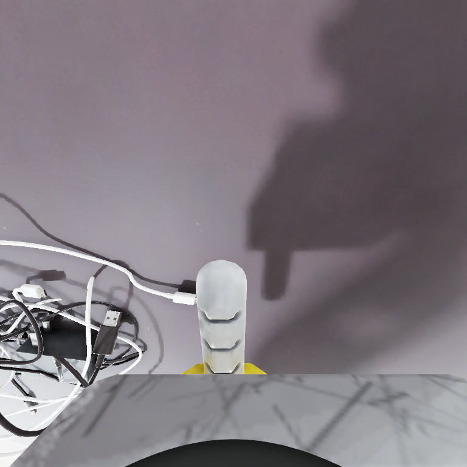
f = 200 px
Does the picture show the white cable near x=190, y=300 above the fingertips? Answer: yes
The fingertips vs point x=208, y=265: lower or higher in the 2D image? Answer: lower
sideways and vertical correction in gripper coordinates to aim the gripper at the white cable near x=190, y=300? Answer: left by 30 millimetres, then down by 10 millimetres
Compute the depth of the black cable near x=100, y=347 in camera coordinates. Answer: around 171 millimetres
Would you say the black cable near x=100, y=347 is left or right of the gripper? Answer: left
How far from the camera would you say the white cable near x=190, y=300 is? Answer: around 164 millimetres
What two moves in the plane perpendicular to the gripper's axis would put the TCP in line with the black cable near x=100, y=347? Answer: left by 108 millimetres, then down by 51 millimetres
